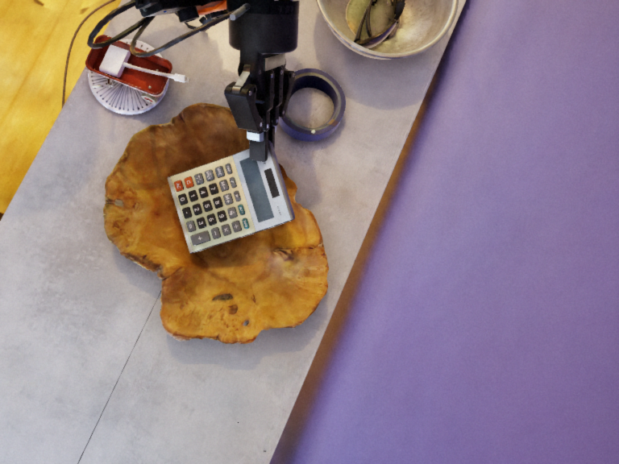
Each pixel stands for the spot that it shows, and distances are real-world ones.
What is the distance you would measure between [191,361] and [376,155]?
1.250ft

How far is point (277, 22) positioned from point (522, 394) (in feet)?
1.338

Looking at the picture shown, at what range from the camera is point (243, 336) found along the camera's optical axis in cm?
60.2

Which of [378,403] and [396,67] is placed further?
[396,67]

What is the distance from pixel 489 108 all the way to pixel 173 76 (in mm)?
382

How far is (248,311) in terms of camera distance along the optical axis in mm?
620

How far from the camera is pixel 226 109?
2.075 feet

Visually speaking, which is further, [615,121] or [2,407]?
[2,407]

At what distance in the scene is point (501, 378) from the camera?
0.908ft

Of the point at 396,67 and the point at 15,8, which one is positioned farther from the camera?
the point at 15,8

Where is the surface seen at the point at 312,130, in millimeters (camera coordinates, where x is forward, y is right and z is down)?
(669, 4, -139)

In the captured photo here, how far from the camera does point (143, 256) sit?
59.8 cm

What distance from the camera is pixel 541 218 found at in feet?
1.002

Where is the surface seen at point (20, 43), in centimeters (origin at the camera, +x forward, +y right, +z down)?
(140.2, -82.7, -53.9)

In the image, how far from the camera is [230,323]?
607mm

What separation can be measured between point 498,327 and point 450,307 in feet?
0.258

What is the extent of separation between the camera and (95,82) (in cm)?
65.3
